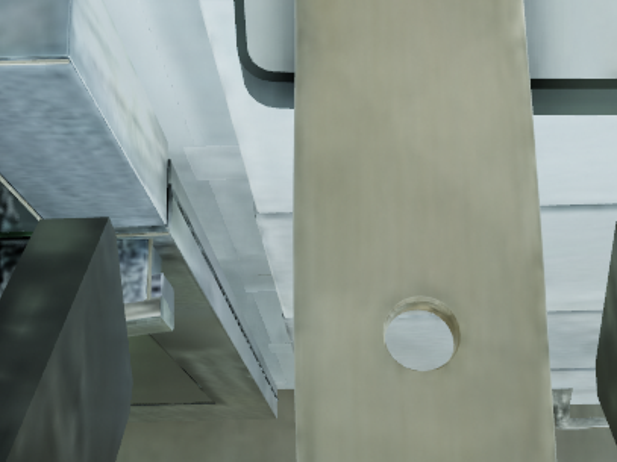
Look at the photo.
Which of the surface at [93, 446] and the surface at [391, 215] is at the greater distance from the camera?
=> surface at [391, 215]
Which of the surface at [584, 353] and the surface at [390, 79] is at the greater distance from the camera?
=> surface at [584, 353]
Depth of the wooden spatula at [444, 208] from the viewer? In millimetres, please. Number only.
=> 115
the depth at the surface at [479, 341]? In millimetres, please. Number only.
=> 111
